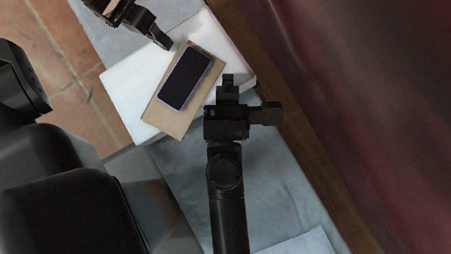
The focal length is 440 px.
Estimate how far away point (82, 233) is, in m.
0.423
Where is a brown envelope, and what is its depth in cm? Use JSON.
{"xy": [169, 125], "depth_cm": 115.7}
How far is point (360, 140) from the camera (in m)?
1.282
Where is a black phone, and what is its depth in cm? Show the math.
Pixel: (190, 65)
Opposite edges: (167, 105), (200, 51)
Size in pixels = √((200 − 167)² + (105 − 51)²) = 63 px
True size ≈ 16.3 cm
Depth = focal length × true size / size in pixels = 440 × 16.3 / 63 = 113.8 cm
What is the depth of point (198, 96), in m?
1.151
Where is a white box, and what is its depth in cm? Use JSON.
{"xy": [134, 80], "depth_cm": 118.0}
